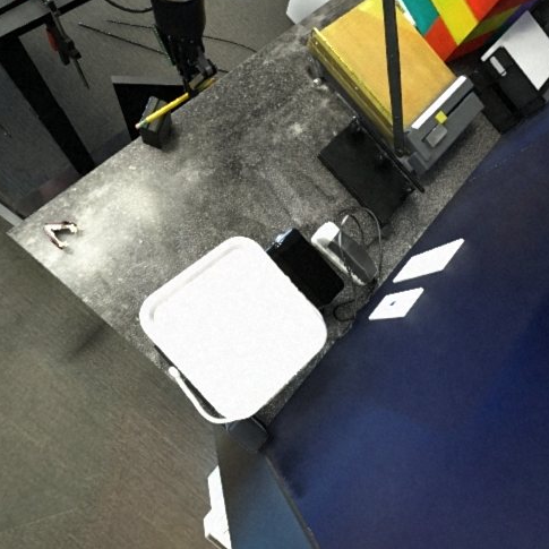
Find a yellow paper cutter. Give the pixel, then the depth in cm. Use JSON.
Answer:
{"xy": [391, 60], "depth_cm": 65.7}

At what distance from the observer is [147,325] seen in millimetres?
377

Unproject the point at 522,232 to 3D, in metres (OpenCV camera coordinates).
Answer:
(0.368, -0.059, 0.450)

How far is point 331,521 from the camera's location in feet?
0.988

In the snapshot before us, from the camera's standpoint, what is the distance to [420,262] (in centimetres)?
65.9

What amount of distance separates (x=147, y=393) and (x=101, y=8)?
6.166ft

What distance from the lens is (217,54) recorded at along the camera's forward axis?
5.787 feet

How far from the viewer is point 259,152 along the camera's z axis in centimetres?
74.5

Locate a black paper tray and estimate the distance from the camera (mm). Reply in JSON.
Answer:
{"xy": [514, 93], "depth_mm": 865}

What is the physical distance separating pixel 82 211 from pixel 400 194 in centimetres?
72.2

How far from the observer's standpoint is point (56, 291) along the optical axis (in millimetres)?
1339

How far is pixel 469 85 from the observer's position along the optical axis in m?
0.855

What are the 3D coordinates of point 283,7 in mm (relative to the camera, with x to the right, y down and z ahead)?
(59, -1549, 1936)

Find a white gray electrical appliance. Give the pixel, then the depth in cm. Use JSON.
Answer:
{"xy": [363, 263], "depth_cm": 67.3}

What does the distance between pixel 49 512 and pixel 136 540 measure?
14.03 inches

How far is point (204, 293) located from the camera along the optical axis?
411mm

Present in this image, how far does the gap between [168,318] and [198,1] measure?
1.425 feet

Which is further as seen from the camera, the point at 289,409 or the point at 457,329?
the point at 289,409

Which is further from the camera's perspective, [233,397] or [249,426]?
[249,426]

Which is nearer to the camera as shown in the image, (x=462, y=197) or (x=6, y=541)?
(x=462, y=197)
